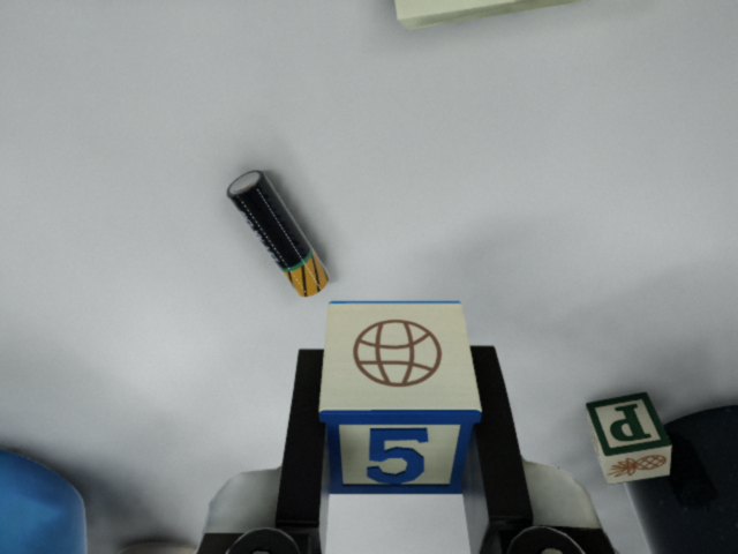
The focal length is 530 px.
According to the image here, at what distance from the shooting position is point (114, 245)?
203 mm

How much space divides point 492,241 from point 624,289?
0.06 m

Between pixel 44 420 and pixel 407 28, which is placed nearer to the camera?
pixel 407 28

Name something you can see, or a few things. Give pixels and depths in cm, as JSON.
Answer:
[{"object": "aa battery", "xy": [256, 197], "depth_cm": 17.3}, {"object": "wooden block", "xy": [378, 435], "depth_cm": 10.0}]

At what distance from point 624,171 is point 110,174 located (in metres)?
0.18

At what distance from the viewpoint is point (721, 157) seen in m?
0.18

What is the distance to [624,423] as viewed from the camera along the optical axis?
0.842ft

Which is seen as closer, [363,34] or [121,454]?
[363,34]

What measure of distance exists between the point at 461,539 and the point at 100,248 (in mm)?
313

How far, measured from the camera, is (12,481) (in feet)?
0.92

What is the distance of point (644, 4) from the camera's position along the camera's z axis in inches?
5.83

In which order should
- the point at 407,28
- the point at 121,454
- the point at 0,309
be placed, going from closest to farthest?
the point at 407,28, the point at 0,309, the point at 121,454

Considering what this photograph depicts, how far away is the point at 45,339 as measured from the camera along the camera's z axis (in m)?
0.24

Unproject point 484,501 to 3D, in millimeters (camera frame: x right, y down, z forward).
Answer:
(19, 37, 88)

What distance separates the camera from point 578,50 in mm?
156

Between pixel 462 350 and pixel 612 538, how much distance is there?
0.36 meters

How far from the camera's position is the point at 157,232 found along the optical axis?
0.20 meters

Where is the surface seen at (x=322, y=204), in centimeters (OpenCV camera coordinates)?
(-1.7, -2.6, 19.2)
